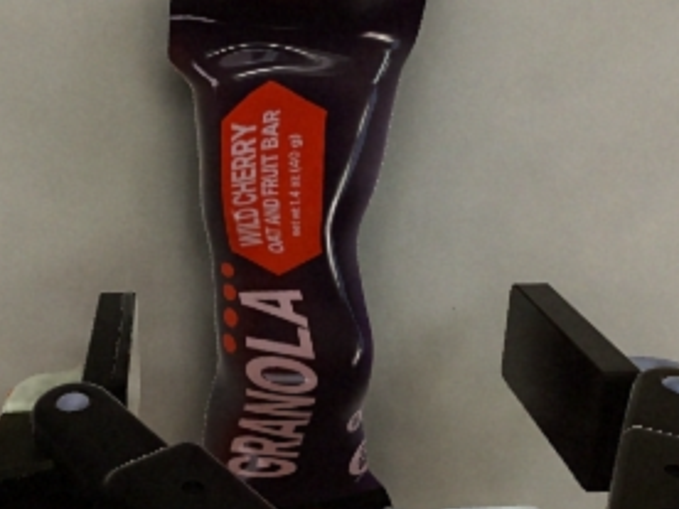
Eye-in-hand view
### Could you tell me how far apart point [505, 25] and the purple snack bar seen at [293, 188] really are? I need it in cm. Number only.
5.5

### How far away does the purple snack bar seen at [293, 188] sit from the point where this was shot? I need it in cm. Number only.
16.3

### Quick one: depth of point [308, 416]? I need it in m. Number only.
0.189

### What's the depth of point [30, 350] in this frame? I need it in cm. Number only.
19.6

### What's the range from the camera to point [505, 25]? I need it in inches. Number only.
6.9

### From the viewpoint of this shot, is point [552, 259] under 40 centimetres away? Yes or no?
yes

